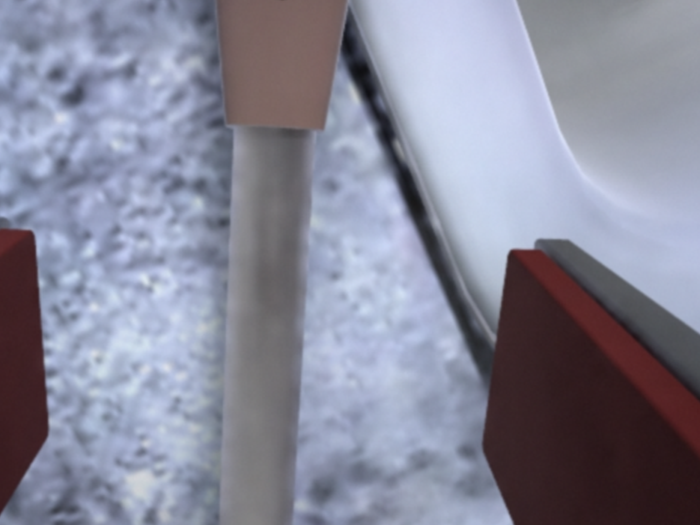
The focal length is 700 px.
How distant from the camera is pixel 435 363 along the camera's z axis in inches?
6.01

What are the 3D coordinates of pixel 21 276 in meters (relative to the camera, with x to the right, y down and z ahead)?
(-0.031, 0.001, 0.064)

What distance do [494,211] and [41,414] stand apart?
98mm

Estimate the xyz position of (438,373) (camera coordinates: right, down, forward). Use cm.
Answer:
(1.9, 2.4, 15.3)

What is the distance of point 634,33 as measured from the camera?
309 millimetres

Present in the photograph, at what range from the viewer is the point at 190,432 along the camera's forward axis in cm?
15.3

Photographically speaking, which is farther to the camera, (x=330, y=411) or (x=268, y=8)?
(x=330, y=411)

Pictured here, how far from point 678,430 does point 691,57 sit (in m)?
0.28

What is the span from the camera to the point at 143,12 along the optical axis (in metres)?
0.13

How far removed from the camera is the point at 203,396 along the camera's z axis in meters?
0.15

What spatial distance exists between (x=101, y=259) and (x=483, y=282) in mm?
79

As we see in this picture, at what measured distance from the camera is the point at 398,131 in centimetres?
13.8

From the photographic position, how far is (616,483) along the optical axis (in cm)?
4.6

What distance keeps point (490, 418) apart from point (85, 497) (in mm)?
116

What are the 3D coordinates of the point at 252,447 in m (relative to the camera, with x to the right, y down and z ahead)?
(-0.016, 0.030, 0.115)

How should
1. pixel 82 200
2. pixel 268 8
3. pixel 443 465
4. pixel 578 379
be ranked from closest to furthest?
1. pixel 578 379
2. pixel 268 8
3. pixel 82 200
4. pixel 443 465

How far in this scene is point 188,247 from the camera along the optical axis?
5.59 inches

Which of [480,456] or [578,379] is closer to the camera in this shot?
[578,379]

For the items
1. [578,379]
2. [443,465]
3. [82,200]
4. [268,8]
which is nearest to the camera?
[578,379]

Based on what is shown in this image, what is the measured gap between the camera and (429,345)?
15.2 centimetres

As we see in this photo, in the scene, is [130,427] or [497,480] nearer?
[497,480]

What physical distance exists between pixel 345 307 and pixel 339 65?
5.0 cm
